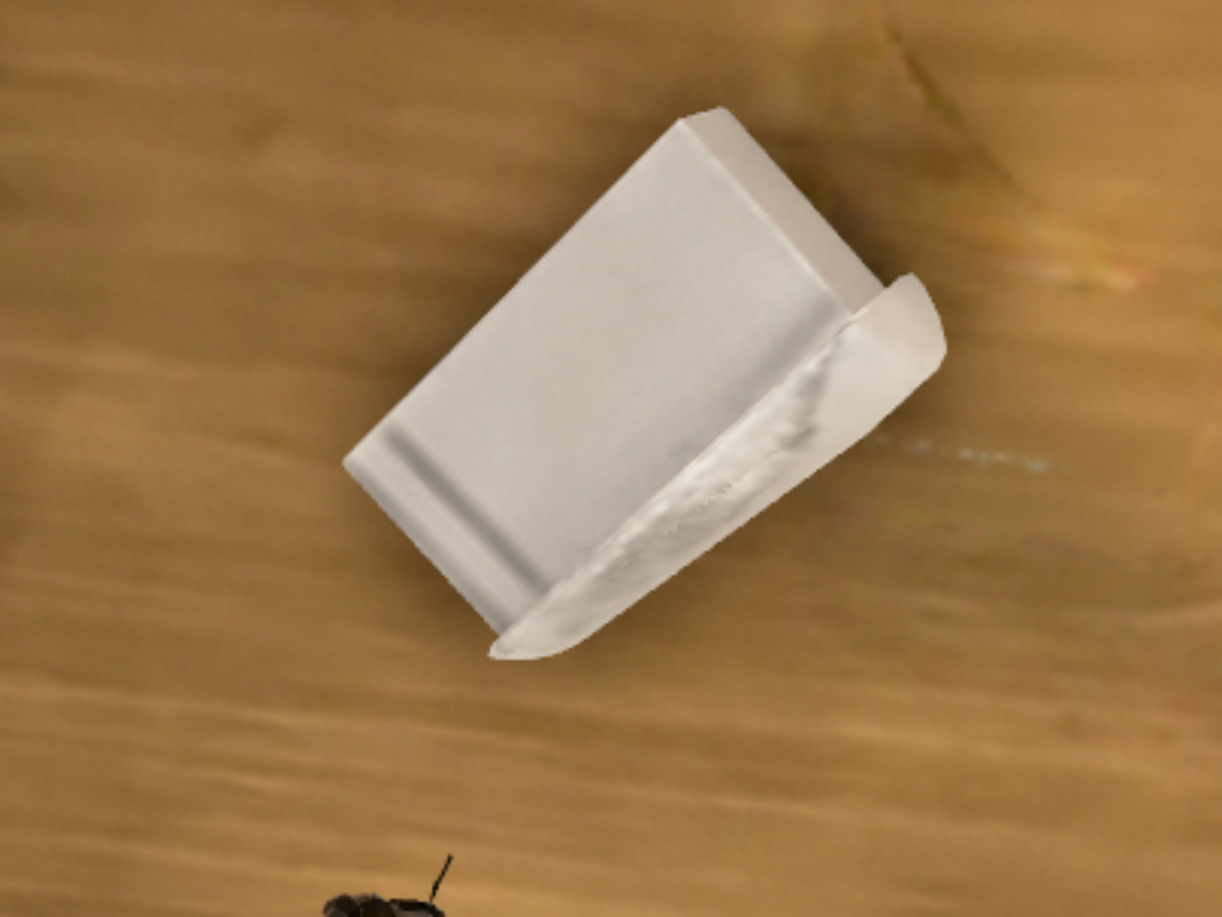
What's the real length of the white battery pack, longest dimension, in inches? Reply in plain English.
I'd say 2.0 inches.
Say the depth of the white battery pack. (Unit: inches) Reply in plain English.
Maybe 6.5 inches.
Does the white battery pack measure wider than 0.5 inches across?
yes
